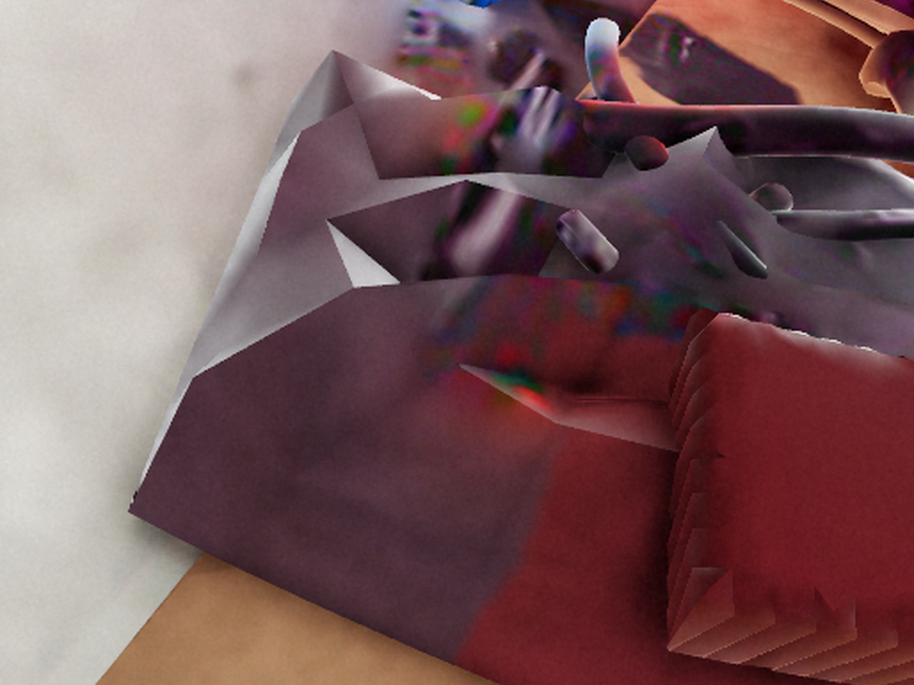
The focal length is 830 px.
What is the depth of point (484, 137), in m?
0.236
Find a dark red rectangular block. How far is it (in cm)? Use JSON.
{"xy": [870, 536], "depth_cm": 13.7}
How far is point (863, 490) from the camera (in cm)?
14.3
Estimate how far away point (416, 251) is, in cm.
20.8
